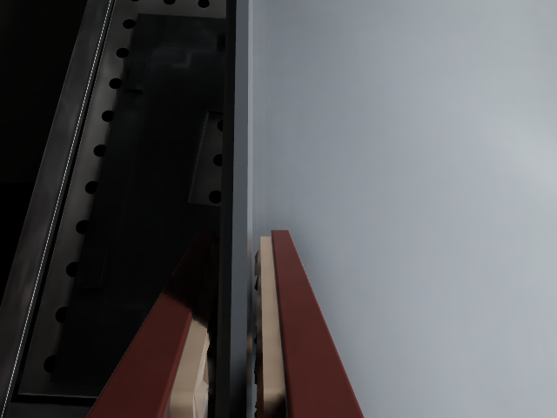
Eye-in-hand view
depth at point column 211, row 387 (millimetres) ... 41
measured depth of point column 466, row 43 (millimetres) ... 102
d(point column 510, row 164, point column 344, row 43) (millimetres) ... 53
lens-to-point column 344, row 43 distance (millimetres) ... 100
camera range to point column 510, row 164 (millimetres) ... 92
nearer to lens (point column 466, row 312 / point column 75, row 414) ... point column 466, row 312
